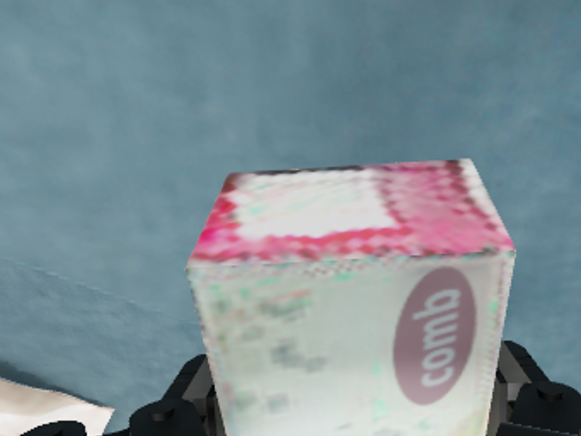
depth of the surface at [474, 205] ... 10.8 centimeters.
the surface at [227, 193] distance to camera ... 12.7 centimeters.
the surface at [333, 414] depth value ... 11.8 centimeters.
